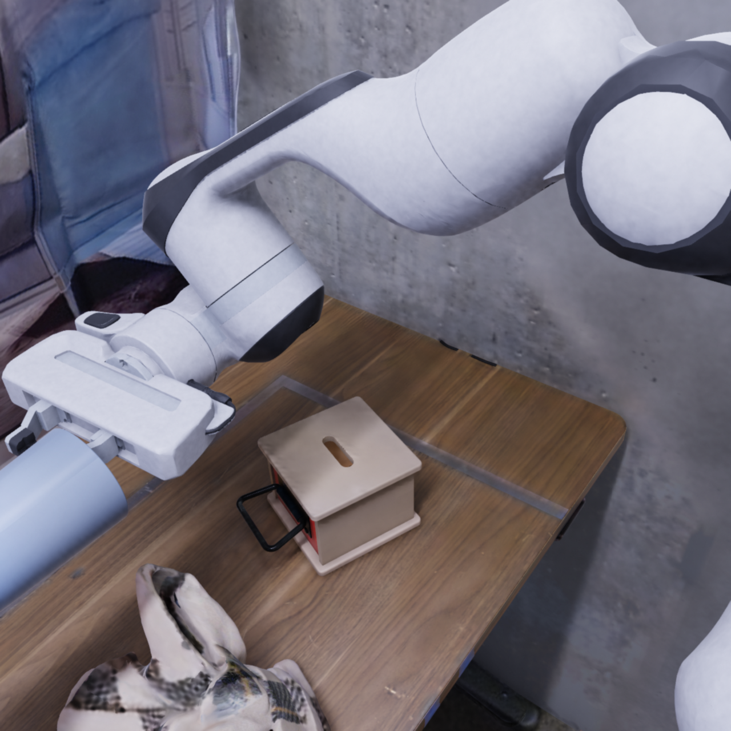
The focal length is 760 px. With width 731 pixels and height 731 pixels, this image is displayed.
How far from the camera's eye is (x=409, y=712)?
784mm

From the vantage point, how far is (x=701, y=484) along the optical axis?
109.9 cm

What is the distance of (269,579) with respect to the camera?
91.6 cm

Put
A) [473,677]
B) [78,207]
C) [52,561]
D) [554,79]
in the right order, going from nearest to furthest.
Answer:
[554,79] < [52,561] < [78,207] < [473,677]

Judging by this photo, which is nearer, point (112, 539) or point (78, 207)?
point (112, 539)

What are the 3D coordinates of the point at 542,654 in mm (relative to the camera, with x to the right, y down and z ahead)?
(362, 593, 1556)

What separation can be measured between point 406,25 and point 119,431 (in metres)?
0.702

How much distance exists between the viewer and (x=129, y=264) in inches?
45.82

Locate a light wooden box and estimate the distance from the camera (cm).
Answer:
[358, 491], 87.2 cm

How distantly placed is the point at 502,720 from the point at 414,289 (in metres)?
0.974

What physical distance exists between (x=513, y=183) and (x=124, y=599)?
69.9cm

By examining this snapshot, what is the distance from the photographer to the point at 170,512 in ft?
3.292

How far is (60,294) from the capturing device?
41.31 inches

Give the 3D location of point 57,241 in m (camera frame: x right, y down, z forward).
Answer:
(-0.423, -0.170, 1.044)

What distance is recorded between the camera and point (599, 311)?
105.6 cm

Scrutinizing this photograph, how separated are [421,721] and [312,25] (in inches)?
36.71

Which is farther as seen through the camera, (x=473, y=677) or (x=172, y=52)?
(x=473, y=677)

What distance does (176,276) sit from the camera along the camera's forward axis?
1.257m
